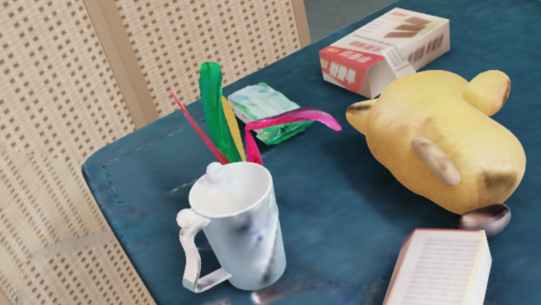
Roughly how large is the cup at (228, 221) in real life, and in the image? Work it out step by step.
Real size ≈ 12.1 cm
Edge pixels: (223, 164), (235, 286)
Apparent size = √((235 - 223)² + (286 - 164)²) = 123 px
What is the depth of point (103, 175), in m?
0.833
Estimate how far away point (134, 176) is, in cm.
80.7
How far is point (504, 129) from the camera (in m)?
0.549
